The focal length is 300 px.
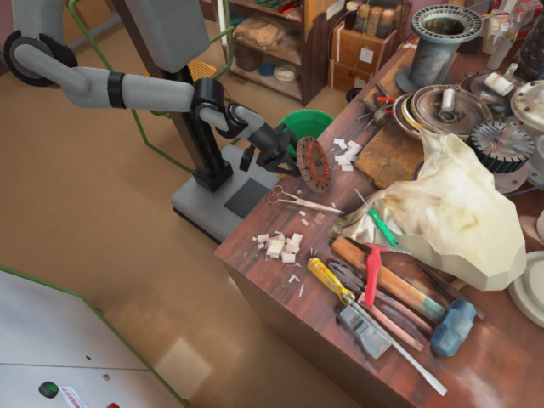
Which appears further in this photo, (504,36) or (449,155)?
(504,36)

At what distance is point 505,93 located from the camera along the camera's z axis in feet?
2.359

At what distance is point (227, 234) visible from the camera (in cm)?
135.8

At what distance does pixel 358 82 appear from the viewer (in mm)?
1939

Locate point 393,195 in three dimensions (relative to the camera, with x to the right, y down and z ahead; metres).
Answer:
(0.239, -0.016, 0.589)

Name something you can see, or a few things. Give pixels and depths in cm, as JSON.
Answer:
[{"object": "stator stand", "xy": [431, 30], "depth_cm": 79.9}, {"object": "sledge hammer", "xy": [443, 338], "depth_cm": 49.2}, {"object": "pliers", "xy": [349, 282], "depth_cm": 58.2}, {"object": "translucent plastic bag", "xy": [472, 224], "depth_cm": 49.5}, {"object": "brown motor stator", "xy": [311, 168], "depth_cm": 64.4}]

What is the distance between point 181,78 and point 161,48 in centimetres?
22.2

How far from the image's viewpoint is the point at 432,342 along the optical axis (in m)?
0.504

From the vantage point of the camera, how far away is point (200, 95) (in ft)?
1.803

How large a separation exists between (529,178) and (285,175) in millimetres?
526

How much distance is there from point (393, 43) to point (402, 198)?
1.575m

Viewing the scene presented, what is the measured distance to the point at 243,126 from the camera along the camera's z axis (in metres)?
0.589

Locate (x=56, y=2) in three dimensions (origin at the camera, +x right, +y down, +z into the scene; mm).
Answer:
(-354, -330, 490)

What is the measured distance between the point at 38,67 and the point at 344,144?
2.124ft

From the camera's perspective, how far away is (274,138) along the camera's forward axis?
63.9cm

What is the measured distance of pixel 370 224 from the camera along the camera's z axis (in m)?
0.598

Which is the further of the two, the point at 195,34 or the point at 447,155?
the point at 195,34

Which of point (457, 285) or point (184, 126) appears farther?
point (184, 126)
